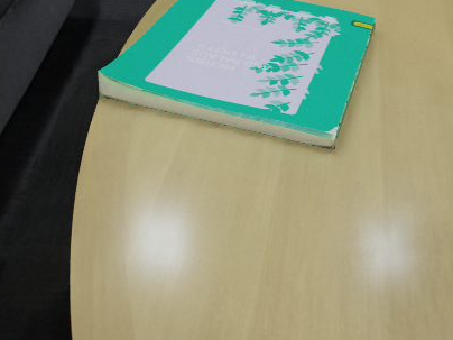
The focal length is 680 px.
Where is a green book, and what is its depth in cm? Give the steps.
Pixel: (178, 71)
Endpoints: (144, 33), (356, 86)
Size in the image = sqrt((356 - 144)^2 + (86 - 33)^2) = 219 px
Real size: about 19.3 cm
Distance = focal length * real size / size in the image = 680 * 19.3 / 219 = 59.9 cm
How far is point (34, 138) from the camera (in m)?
1.361
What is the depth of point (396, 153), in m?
0.527
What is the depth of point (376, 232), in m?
0.448
